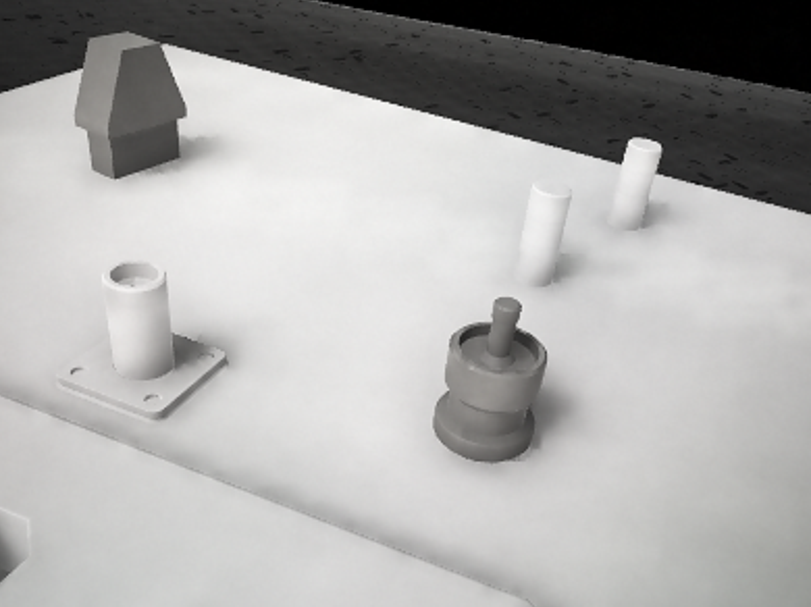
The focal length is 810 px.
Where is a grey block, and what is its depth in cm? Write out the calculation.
Position in the image: (123, 96)
Endpoints: (74, 118), (176, 84)
Span in the image = sqrt((176 - 74)**2 + (118 - 84)**2) = 108 px
Actual span ~ 2.2 cm
Distance = focal length * actual span / span in the image = 810 * 2.2 / 108 = 16.5 cm
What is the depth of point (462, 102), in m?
0.265
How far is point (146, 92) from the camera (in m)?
0.166
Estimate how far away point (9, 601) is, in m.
0.077
